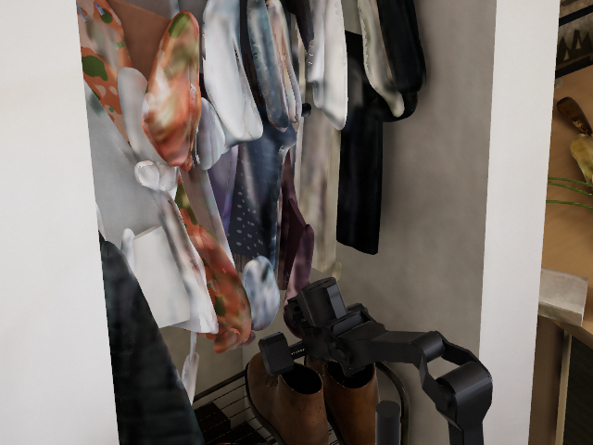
> So how far away from us is the point at <374, 372> in this picture? Use a full sentence.
The point at <374, 372> lies at roughly 3.74 meters from the camera.
> Work out how far the point at <574, 98> is from the camera's viewpoint. Use a full sentence.
The point at <574, 98> has a depth from the camera of 4.28 meters.
> What's the depth of the point at <231, 107> in this frame? Use a full sentence.
The point at <231, 107> lies at roughly 3.21 meters from the camera.
> What is the depth value of the point at <230, 325>? Use a full sentence.
Looking through the camera, the point at <230, 325> is about 3.40 meters away.
